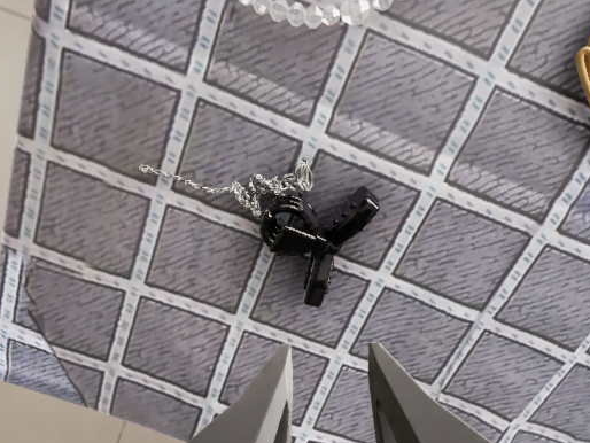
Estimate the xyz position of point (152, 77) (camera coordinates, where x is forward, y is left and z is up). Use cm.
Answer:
(11.4, 4.6, 4.7)

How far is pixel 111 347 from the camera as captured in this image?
0.15 metres

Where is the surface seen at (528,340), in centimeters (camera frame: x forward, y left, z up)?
(13.9, -9.1, -4.6)

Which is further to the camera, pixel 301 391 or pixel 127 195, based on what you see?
pixel 301 391

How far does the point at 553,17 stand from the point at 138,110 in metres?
0.13

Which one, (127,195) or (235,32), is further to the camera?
(127,195)

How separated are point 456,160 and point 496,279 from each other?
48 mm

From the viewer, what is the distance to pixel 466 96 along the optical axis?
10.9 cm

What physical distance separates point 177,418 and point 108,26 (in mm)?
159

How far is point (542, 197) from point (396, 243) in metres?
0.05

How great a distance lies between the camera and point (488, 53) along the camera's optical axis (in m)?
0.10

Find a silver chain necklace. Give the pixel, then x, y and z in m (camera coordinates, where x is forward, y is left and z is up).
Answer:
[276, 180], at (0.121, 0.006, 0.014)

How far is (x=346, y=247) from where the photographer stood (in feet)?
0.43

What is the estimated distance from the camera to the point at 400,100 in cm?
11.1

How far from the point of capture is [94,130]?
0.12 meters

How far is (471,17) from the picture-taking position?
0.10 metres

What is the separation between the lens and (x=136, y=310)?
14.7cm

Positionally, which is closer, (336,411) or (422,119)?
(422,119)
